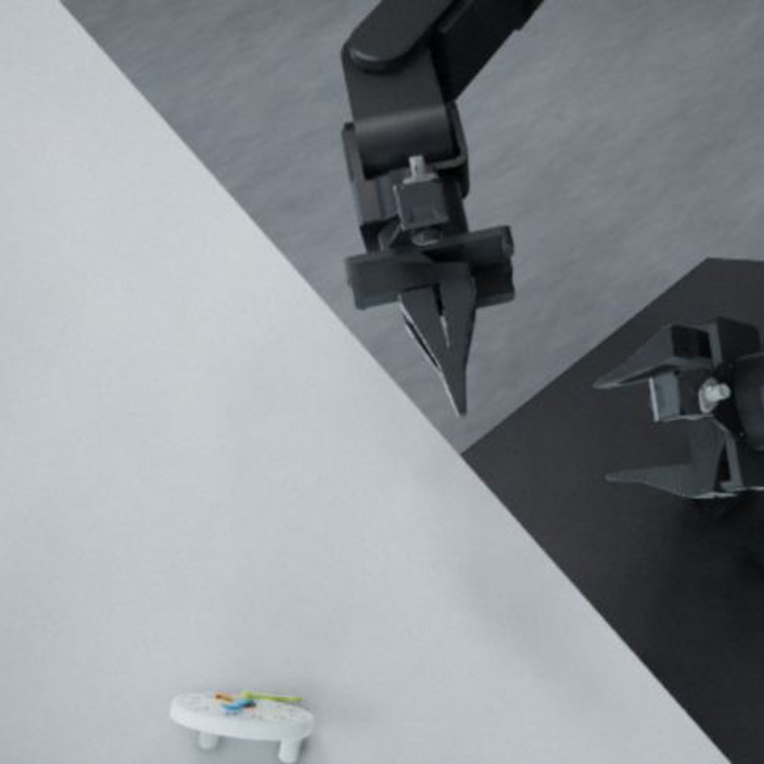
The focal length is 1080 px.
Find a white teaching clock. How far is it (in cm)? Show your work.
Position in the image: (199, 709)
Edge pixels: (170, 709), (310, 732)
Apparent size = √((310 − 170)² + (732 − 709)²) = 142 px
True size ≈ 9.0 cm
Depth = focal length × true size / apparent size = 1080 × 9.0 / 142 = 68.5 cm
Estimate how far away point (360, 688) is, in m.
0.767
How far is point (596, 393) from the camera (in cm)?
142.4
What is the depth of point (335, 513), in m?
0.827
